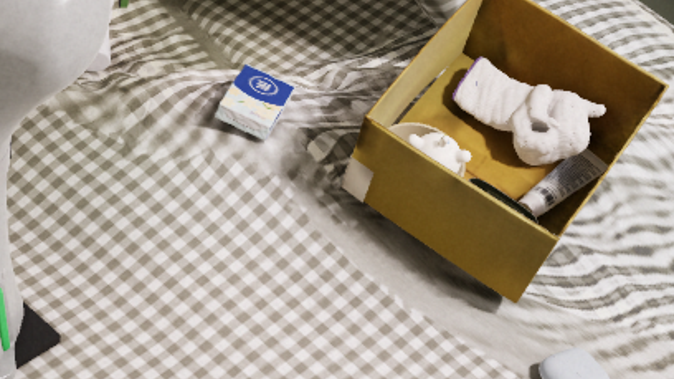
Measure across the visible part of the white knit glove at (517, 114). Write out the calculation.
Actual span: about 13.1 cm
Endpoints: (456, 89), (587, 143)
Apparent span = sqrt((587 - 456)^2 + (143 - 89)^2) = 142 px
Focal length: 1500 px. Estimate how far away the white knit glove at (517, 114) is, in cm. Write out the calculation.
Depth = focal length * actual span / apparent span = 1500 * 13.1 / 142 = 138.4 cm
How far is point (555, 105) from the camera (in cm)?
135.9
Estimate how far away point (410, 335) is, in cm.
127.2
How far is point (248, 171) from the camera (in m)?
1.35
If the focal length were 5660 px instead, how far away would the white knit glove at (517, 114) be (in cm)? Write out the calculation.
Depth = focal length * actual span / apparent span = 5660 * 13.1 / 142 = 522.2 cm
